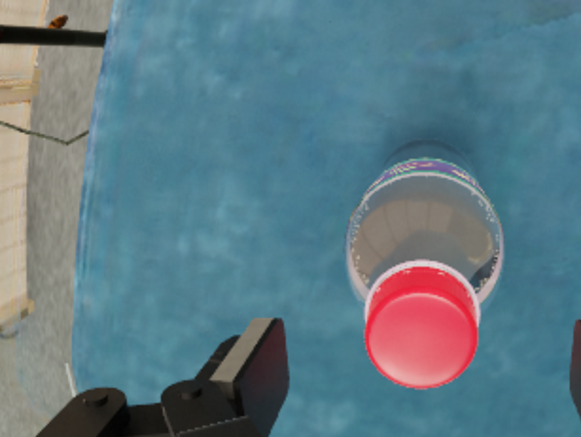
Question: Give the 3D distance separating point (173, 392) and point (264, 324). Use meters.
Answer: 0.038m

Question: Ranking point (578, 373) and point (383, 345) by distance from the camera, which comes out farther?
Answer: point (383, 345)

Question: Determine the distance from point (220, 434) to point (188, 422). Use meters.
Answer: 0.015m

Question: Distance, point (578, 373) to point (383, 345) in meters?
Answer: 0.050m

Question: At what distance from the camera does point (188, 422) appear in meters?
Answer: 0.104m

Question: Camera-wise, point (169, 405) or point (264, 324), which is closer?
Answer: point (169, 405)

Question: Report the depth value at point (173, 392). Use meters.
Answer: 0.115m

